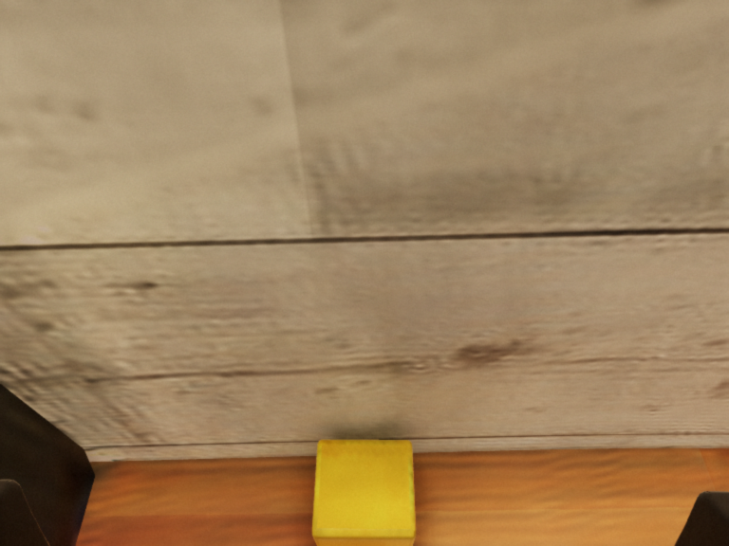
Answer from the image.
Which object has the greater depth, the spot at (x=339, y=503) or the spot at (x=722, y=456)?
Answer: The spot at (x=722, y=456)
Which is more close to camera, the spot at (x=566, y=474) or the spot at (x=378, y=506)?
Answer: The spot at (x=378, y=506)
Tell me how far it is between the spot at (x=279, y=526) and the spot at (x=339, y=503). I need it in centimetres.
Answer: 3.7 cm
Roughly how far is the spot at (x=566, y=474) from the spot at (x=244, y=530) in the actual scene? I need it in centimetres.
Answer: 11.3 cm
